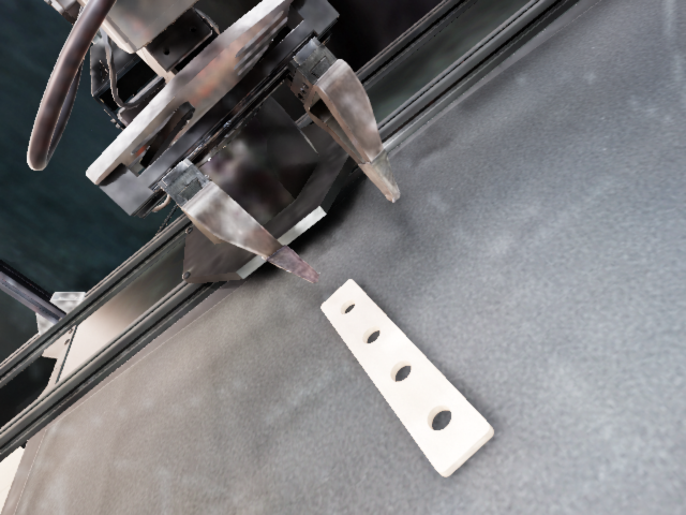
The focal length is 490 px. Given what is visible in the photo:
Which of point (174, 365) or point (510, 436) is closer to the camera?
point (510, 436)

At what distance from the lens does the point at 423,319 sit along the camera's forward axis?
10.68 inches

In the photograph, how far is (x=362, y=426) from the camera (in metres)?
0.25

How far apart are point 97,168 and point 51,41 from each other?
16.35 inches

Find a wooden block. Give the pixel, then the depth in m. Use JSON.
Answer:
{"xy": [396, 353], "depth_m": 0.258}

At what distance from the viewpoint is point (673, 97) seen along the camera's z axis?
0.893ft

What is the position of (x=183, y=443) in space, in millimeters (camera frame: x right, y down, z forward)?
(-105, 123, 325)

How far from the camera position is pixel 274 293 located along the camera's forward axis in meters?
0.39

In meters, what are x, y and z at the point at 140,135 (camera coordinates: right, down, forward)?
(-0.096, -0.058, 0.233)

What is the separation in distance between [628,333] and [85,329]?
58.5 centimetres

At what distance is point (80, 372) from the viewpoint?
45.9 centimetres

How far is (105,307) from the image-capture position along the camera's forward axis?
1.989ft

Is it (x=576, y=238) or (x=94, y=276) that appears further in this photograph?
(x=94, y=276)

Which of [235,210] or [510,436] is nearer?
[510,436]

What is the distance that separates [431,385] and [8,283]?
0.56 metres

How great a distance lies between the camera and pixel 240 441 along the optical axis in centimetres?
29.3

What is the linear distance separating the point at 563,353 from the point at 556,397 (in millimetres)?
20

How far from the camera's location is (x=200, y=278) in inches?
16.88
